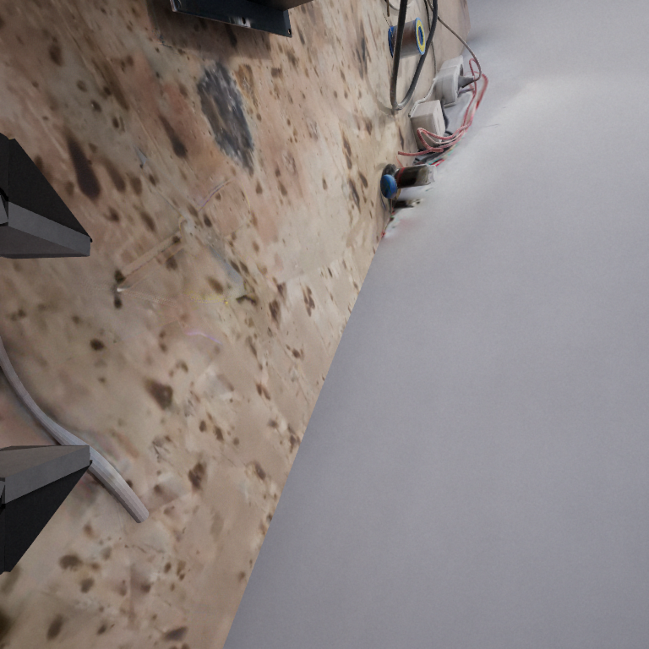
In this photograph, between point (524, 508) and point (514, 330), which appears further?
point (514, 330)

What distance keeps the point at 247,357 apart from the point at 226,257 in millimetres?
83

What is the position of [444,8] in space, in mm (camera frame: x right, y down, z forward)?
(247, -653, 960)

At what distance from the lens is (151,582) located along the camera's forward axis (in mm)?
289

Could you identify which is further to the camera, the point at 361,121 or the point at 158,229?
the point at 361,121

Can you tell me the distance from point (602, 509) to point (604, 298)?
21.9cm

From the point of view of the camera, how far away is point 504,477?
14.64 inches

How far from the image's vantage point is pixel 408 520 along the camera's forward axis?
373 mm

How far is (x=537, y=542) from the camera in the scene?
1.092 feet

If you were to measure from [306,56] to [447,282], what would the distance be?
0.952 ft

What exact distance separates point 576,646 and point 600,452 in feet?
0.451

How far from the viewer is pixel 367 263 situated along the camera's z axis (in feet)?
2.029

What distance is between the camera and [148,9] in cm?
29.2

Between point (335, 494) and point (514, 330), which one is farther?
point (514, 330)

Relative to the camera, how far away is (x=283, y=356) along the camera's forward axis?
0.433 meters

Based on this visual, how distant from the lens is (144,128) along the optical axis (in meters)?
0.287

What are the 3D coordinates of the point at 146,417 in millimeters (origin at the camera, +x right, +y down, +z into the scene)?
(-109, 57, 285)
